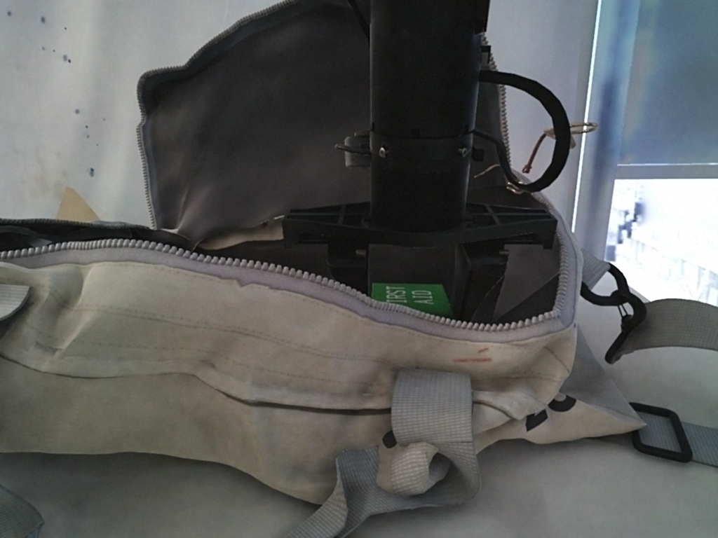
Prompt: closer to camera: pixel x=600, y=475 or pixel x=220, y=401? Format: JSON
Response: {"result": "pixel x=220, y=401"}

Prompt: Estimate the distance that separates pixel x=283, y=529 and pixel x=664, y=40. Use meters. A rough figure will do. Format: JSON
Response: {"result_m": 1.05}

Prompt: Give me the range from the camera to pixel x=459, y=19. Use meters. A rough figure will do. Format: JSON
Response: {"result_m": 0.20}

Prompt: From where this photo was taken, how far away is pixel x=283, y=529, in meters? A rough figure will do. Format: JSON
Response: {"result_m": 0.20}

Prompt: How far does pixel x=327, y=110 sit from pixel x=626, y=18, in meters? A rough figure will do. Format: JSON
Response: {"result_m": 0.77}

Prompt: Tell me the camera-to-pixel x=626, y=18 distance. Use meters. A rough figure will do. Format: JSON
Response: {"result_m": 0.84}

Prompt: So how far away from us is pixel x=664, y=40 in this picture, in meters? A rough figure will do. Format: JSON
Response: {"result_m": 0.84}

